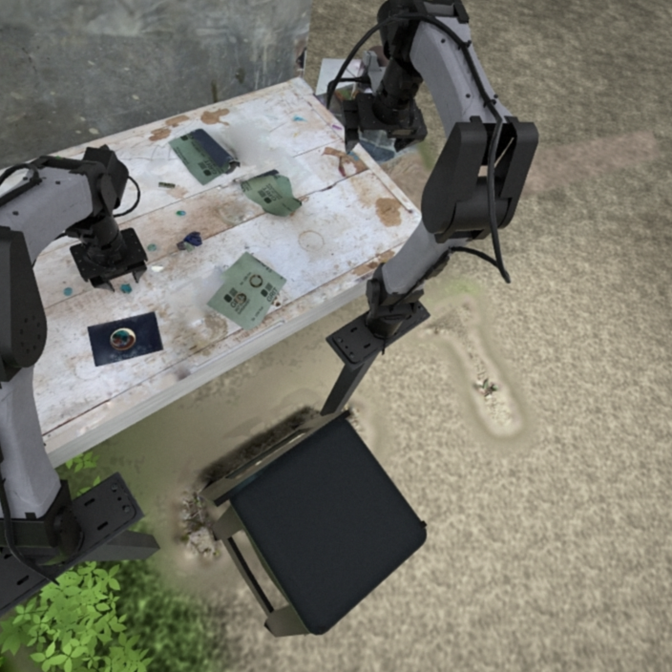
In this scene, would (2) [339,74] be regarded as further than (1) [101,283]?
No

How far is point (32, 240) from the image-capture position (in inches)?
17.40

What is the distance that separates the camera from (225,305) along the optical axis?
2.758ft

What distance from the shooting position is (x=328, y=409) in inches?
52.70

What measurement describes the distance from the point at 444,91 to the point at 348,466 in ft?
2.280

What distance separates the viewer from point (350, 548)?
85.9 cm

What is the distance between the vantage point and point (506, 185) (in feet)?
1.626

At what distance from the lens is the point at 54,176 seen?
51.1 centimetres

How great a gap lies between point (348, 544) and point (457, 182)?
2.268 ft

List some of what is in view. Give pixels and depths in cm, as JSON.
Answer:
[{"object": "curled green sandpaper", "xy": [279, 205], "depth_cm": 96.1}, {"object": "dark stool", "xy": [329, 481], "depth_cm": 90.6}, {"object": "flat green sandpaper sheet", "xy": [240, 275], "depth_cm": 87.5}, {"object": "folded green sandpaper", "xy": [199, 144], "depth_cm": 100.4}]

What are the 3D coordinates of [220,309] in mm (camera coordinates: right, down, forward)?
(-215, -49, 836)

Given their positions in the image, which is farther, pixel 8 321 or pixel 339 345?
pixel 339 345

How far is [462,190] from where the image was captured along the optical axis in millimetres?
485

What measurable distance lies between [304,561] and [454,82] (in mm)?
803

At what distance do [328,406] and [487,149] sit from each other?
0.943 meters

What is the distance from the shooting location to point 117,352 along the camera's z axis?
76.7cm

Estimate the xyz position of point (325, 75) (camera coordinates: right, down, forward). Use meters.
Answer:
(-0.042, -1.082, 1.863)

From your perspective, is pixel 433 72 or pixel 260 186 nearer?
pixel 433 72
